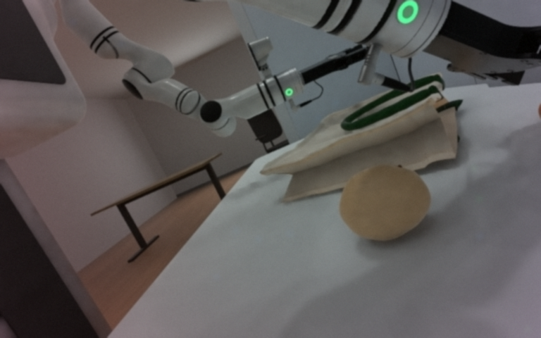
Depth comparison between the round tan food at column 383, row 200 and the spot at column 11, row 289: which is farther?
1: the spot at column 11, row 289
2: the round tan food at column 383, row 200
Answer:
1
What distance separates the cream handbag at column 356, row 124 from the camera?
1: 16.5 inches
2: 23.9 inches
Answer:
1
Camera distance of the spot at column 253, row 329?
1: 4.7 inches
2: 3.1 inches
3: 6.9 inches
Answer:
3
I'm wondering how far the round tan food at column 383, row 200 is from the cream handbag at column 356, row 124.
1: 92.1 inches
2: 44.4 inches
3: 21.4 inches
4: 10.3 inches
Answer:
4
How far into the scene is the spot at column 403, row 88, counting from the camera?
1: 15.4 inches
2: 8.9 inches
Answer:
2
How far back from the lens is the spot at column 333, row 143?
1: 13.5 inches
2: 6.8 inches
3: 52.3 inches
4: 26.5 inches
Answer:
1
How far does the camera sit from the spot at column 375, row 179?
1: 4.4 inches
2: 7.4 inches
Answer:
2
